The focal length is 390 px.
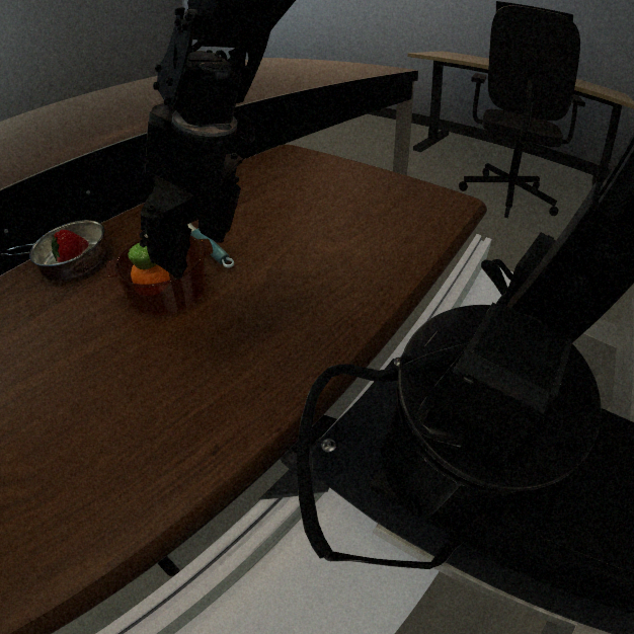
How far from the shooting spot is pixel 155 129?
0.194m

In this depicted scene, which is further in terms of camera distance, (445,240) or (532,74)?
(532,74)

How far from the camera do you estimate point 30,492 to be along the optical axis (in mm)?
192

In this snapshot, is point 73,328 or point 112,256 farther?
point 112,256

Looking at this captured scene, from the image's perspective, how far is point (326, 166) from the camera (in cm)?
57.7

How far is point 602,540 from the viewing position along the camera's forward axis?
0.128 meters

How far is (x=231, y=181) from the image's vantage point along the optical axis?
0.850ft

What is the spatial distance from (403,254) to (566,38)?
1.773 meters

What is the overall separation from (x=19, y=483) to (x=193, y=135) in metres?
0.259

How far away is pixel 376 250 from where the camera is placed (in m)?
0.404

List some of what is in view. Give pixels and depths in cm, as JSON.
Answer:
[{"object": "silver metal pan", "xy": [62, 272], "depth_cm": 34.5}]

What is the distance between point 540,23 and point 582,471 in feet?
6.400

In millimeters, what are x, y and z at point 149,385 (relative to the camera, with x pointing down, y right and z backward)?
(55, -124, -270)

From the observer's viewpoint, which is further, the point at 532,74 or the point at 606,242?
the point at 532,74

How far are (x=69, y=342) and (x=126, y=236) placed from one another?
181 mm

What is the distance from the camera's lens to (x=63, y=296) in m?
0.339

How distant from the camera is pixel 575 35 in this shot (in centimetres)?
115.0

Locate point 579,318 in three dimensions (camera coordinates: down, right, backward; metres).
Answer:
(0.004, 0.087, -0.108)
